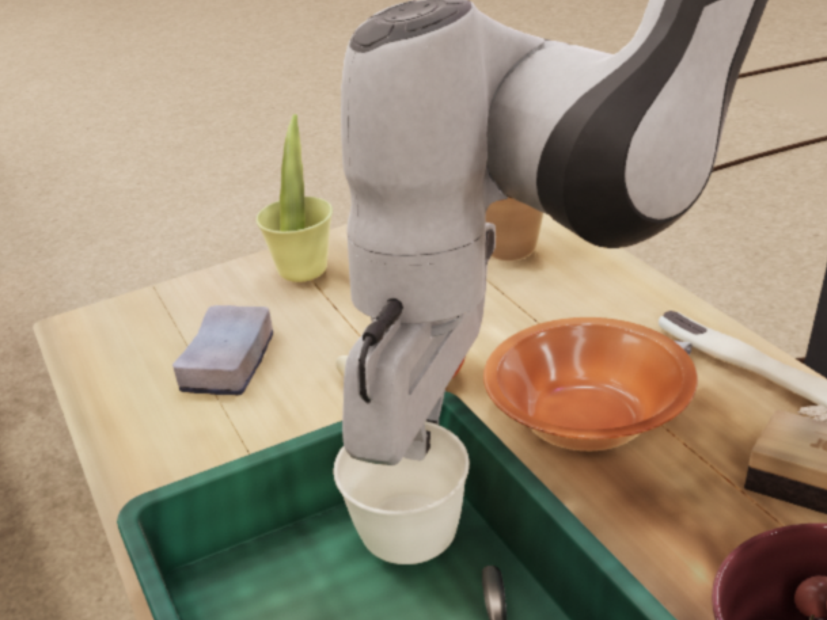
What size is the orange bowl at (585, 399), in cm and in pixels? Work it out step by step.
Actual size ≈ 16.2 cm
Edges: (483, 383), (697, 383)
Size in the image = 697 - 483 = 214 px
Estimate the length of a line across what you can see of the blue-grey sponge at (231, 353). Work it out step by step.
Actual size ≈ 6.7 cm
Edges: (198, 333), (256, 368)
Size in the image = √((256 - 198)² + (368 - 333)²) = 68 px
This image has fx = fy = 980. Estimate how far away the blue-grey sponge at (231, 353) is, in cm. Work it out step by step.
Depth = focal length · actual size / size in the image = 980 · 6.7 / 68 = 96.6 cm
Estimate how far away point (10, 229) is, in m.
2.338
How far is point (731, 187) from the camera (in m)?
2.004
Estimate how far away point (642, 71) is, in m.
0.508
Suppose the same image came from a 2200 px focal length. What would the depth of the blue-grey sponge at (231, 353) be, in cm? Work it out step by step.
Depth = focal length · actual size / size in the image = 2200 · 6.7 / 68 = 216.8 cm
